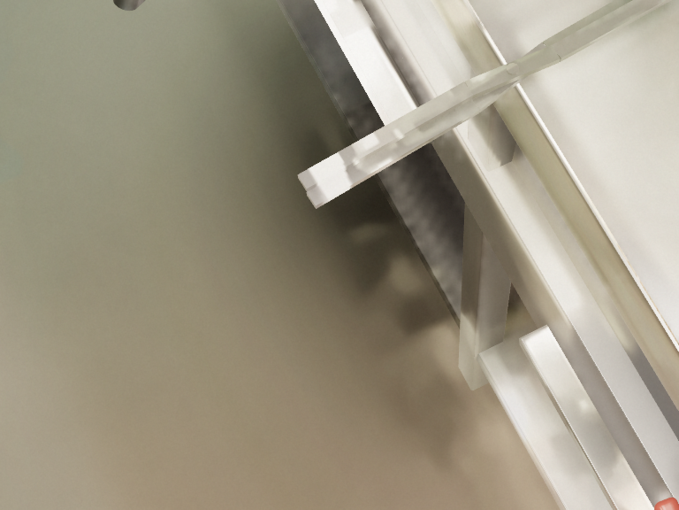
[request] Which of these is closer to the viewer: the spot at (400, 133) or the spot at (530, 356)?
[reply] spot at (400, 133)
[request] Compared to the spot at (315, 204), how much farther from the lens is the spot at (360, 47) (feet)?
[reply] 1.4
[request] What is the depth value of the spot at (367, 22) (feet)?
[reply] 4.3
[request] Please report the distance between the lens and the spot at (414, 99). Measure in feet.
[reply] 4.2
[request] What's the 3D distance the spot at (530, 356) to the spot at (383, 46) (feet)?
[reply] 1.0
